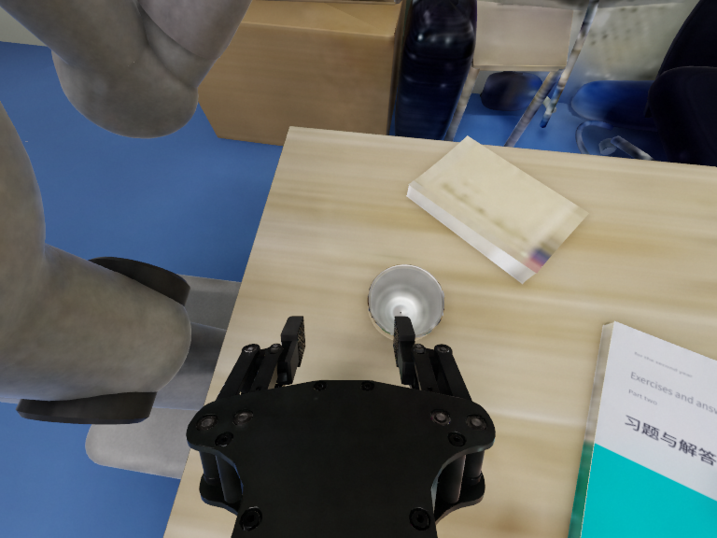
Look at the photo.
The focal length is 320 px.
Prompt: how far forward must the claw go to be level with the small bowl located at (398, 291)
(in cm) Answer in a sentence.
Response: I'd say 20.2 cm.

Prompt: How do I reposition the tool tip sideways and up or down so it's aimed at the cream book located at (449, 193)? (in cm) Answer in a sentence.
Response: Correction is 12.4 cm to the right and 3.7 cm up.

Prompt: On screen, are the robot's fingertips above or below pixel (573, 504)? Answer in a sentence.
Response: The robot's fingertips appear above pixel (573, 504) in the frame.

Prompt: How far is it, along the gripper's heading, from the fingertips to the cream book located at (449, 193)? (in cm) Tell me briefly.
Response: Still 28.4 cm.

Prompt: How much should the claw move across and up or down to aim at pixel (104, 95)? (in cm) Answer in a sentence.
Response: You'd go 24.6 cm to the left and 14.0 cm up.

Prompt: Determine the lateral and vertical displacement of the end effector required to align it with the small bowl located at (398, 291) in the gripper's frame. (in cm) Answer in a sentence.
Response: In gripper coordinates, pointing the fingers straight at the small bowl located at (398, 291) calls for a shift of 5.2 cm to the right and 6.7 cm down.

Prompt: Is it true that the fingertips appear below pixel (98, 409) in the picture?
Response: No.

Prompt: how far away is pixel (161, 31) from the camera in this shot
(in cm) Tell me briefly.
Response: Around 29.8 cm.

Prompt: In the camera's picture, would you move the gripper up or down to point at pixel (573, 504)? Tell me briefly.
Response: Down, in the image.

